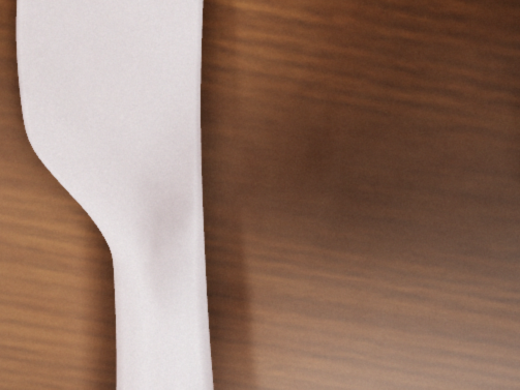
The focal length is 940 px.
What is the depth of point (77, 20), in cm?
10.6
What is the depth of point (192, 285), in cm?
11.5
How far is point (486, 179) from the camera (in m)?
0.119
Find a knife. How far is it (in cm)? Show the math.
Location: (92, 99)
Opposite edges: (19, 92), (200, 92)
Apparent size = 200 - 19 = 181 px
Real size ≈ 2.1 cm
Distance from the camera = focal length * real size / apparent size = 940 * 2.1 / 181 = 10.9 cm
